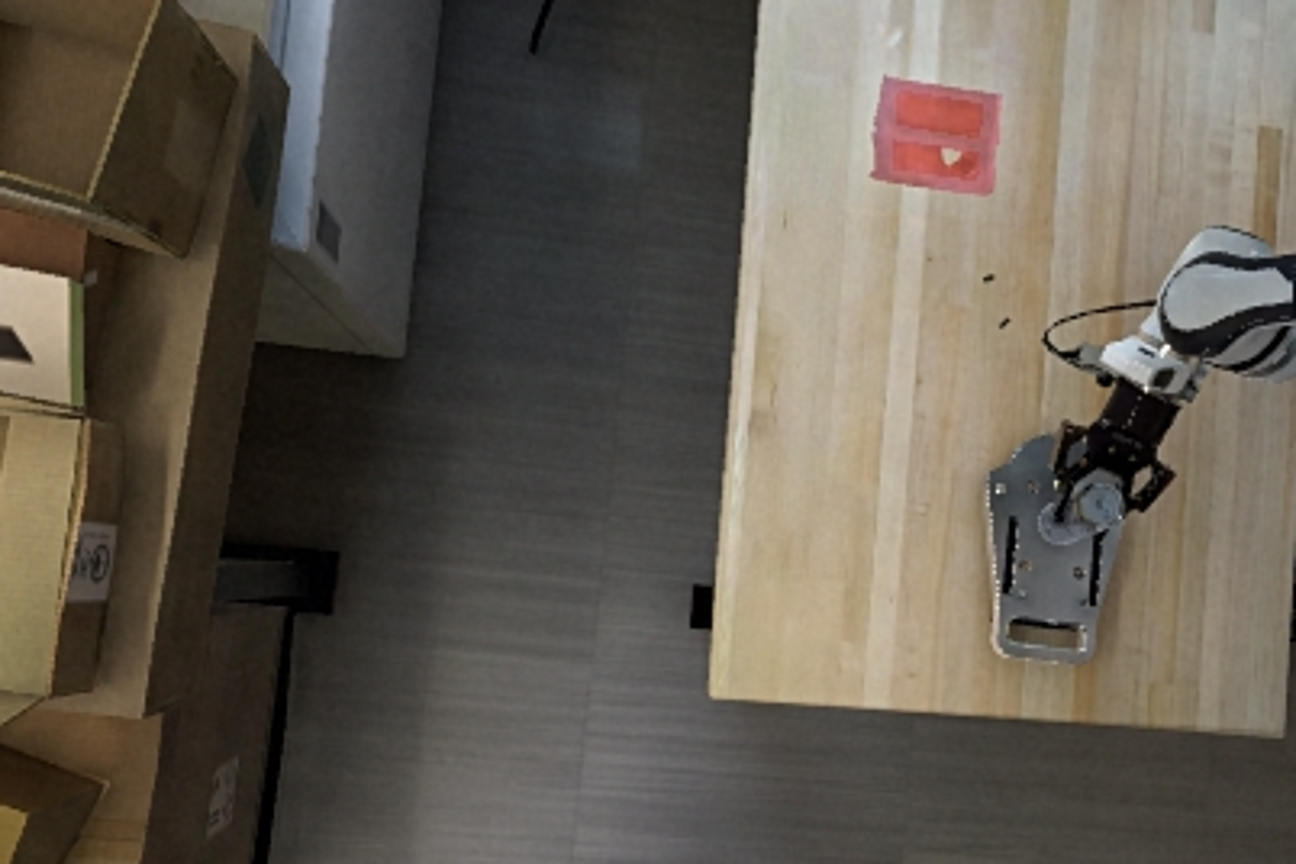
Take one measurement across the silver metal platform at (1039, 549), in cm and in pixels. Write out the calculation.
Real size ≈ 17.0 cm
Endpoints: (986, 553), (1118, 545)
Apparent size = √((1118 - 986)² + (553 - 545)²) = 132 px
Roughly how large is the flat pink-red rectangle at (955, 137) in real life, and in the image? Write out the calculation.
Real size ≈ 21.3 cm
Endpoints: (851, 124), (1018, 146)
Apparent size = √((1018 - 851)² + (146 - 124)²) = 168 px
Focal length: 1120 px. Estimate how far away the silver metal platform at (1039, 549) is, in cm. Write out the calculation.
Depth = focal length · real size / apparent size = 1120 · 17.0 / 132 = 144.2 cm
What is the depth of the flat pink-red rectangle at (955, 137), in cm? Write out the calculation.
Depth = focal length · real size / apparent size = 1120 · 21.3 / 168 = 142.0 cm
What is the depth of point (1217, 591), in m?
1.446
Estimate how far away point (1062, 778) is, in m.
2.177
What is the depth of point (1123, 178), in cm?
143.8
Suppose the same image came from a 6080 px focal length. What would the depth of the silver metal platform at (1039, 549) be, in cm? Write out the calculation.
Depth = focal length · real size / apparent size = 6080 · 17.0 / 132 = 783.0 cm
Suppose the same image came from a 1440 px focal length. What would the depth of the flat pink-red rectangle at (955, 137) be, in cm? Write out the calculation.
Depth = focal length · real size / apparent size = 1440 · 21.3 / 168 = 182.6 cm
